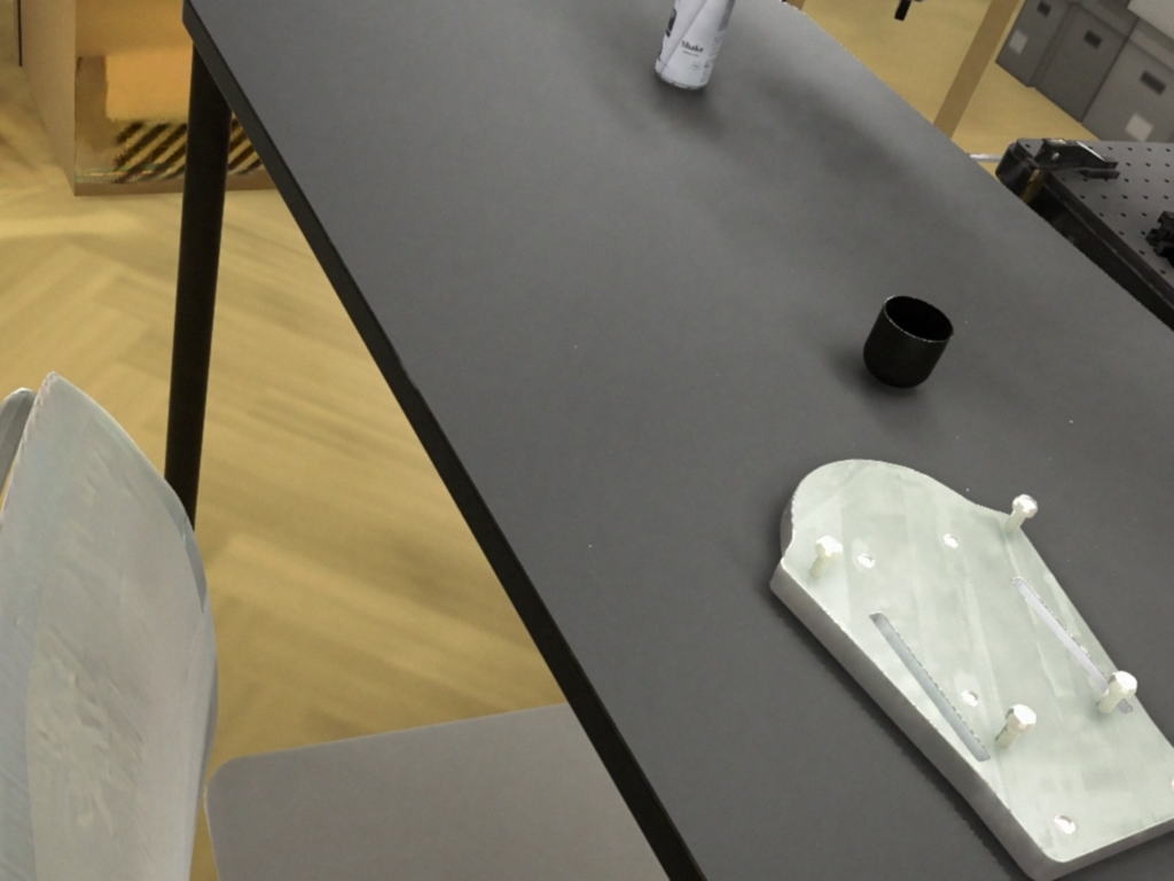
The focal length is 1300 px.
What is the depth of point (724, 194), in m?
1.09
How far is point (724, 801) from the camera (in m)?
0.64
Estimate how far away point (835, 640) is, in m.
0.72
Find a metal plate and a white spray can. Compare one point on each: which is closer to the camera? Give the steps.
Metal plate: at (1053, 724), depth ~ 70.4 cm
White spray can: at (687, 47), depth ~ 120.0 cm
Compare the depths: 70.4 < 120.0
Answer: metal plate
